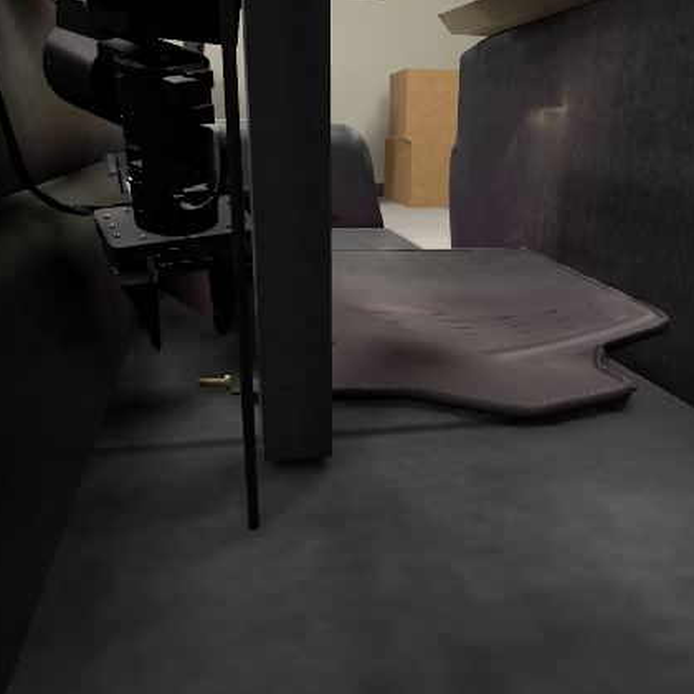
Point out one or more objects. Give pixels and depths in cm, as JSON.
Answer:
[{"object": "dark flat panel", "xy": [504, 331], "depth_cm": 69.7}]

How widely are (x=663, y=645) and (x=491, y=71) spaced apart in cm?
130.7

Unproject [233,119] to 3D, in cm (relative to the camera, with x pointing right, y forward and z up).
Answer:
(-4.8, 30.4, 9.7)

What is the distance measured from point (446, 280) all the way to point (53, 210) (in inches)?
21.55

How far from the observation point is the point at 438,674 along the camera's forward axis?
0.262 meters

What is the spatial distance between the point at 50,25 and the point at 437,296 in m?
0.514

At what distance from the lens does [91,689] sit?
0.259 meters

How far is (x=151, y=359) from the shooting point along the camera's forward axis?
632 millimetres

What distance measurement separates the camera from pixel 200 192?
46.1 centimetres

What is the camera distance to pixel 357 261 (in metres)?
1.010

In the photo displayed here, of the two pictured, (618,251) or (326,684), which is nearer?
(326,684)

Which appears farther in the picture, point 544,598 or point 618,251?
point 618,251

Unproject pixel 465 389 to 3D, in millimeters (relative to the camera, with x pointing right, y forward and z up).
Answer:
(91, 524, -33)

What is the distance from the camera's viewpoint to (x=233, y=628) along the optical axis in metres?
0.290

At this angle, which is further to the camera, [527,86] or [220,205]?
[527,86]

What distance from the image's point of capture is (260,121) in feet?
1.193

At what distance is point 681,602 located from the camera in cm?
30.1

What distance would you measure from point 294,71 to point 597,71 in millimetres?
783
